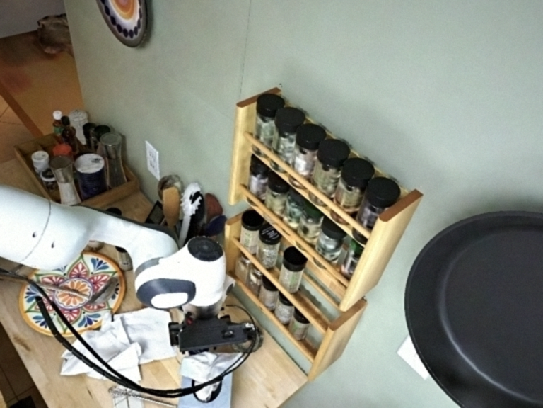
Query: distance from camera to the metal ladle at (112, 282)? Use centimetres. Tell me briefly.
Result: Maybe 123.9 centimetres.
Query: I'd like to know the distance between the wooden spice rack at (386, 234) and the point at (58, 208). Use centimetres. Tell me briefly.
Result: approx 51.7 centimetres
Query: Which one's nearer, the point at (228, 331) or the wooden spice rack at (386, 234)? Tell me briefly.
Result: That would be the wooden spice rack at (386, 234).
